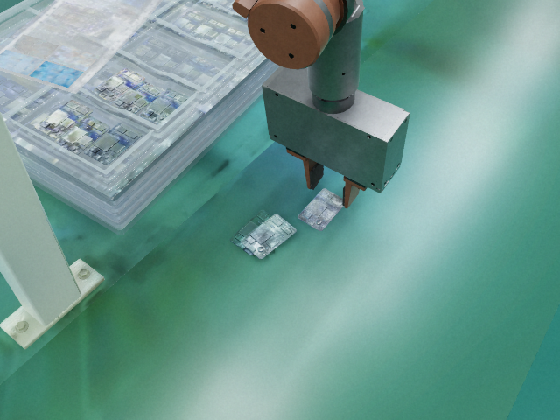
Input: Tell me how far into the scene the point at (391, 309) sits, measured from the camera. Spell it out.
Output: Five hundred seventy-six millimetres
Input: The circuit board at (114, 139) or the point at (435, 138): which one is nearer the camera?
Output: The circuit board at (114, 139)
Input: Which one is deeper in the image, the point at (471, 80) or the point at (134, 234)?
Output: The point at (471, 80)
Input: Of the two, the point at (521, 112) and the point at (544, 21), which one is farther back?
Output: The point at (544, 21)
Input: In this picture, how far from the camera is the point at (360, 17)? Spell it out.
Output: Four hundred thirty-one millimetres
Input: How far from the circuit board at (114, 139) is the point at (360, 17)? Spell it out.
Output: Three hundred fifteen millimetres
